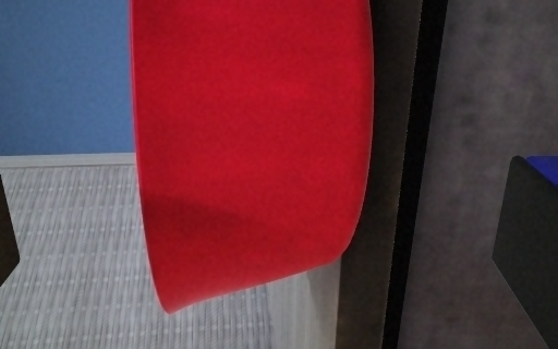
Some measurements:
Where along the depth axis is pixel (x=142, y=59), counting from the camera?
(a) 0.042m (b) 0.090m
b

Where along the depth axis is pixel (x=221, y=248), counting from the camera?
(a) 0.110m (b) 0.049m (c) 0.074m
a

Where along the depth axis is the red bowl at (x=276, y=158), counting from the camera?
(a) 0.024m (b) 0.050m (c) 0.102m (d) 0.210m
c

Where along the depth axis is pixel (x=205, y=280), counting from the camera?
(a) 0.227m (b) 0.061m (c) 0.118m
c

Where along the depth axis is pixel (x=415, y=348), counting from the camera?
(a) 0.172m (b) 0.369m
a

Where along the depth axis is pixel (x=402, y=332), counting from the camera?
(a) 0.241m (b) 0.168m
b

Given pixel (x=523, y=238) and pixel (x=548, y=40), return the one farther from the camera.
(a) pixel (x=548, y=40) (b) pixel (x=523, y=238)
a

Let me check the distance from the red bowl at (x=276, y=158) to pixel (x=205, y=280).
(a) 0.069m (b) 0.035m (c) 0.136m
b

